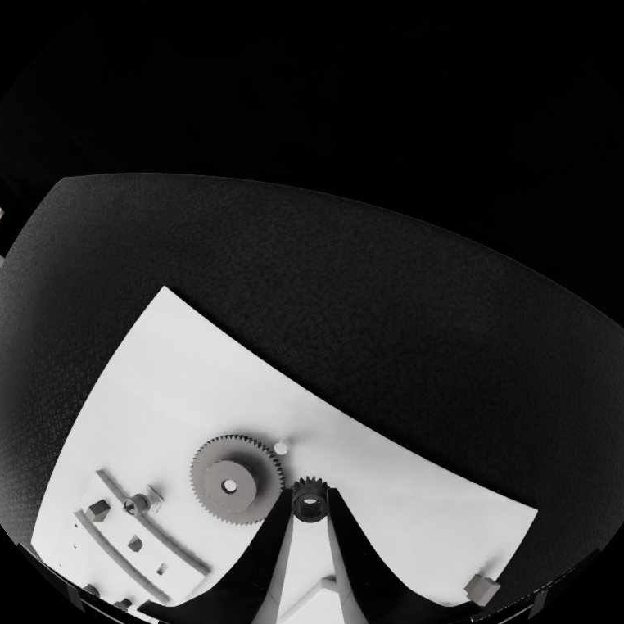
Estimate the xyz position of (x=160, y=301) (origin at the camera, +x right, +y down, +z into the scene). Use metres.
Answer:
(-0.125, -0.009, 0.188)

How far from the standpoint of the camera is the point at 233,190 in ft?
0.798

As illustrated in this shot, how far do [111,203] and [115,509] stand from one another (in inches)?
13.56

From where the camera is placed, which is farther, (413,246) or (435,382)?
(413,246)

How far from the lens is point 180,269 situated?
20.8 cm

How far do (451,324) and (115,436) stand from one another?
28.2cm

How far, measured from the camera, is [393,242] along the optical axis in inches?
8.48

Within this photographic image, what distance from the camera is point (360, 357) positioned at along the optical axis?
0.587ft

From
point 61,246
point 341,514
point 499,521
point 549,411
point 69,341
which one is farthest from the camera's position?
point 61,246

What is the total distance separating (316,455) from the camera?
0.147 m

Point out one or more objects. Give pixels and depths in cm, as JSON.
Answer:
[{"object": "grey round disc", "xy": [234, 462], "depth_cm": 12.7}, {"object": "small grey gear", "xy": [306, 510], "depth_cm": 9.6}, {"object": "grey stepped cylinder", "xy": [133, 507], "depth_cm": 10.5}]

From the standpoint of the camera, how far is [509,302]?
0.637ft

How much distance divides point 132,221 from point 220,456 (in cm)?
26.3

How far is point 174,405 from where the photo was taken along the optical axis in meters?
0.157

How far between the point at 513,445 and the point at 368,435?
132mm

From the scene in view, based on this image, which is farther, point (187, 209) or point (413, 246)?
point (187, 209)

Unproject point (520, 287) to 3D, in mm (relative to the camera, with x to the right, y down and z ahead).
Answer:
(209, -25, 200)

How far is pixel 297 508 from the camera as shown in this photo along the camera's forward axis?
0.090 m
